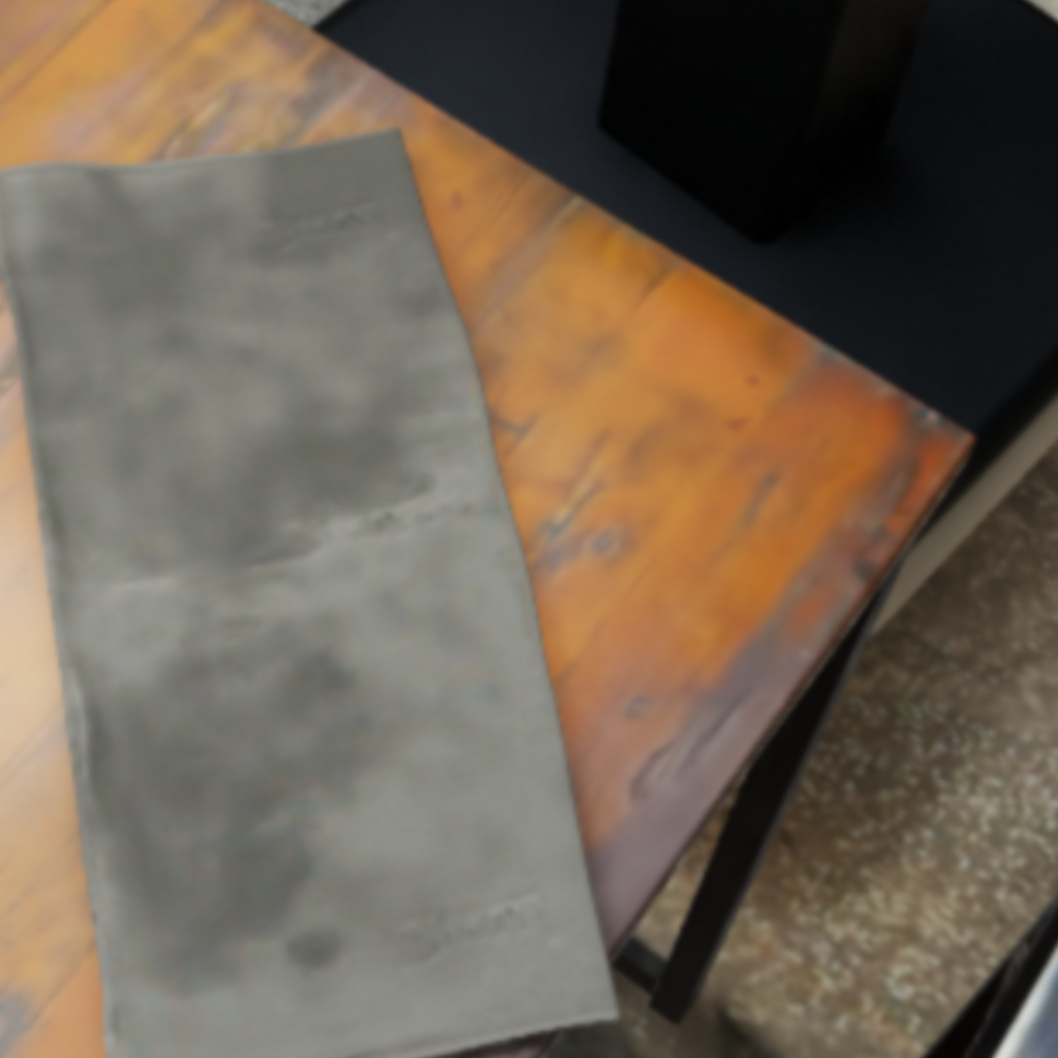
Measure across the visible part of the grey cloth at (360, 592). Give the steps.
True size ≈ 18.5 cm
Edge pixels: (59, 653), (525, 559)
Size in the image = √((525 − 59)² + (653 − 559)²) = 475 px
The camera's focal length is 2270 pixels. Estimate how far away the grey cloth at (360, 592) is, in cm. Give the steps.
Distance = focal length × true size / size in the image = 2270 × 18.5 / 475 = 88.4 cm
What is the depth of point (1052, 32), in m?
1.67
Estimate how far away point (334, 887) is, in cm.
82.5
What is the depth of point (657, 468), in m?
0.93
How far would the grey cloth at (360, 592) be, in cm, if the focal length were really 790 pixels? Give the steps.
Distance = focal length × true size / size in the image = 790 × 18.5 / 475 = 30.8 cm
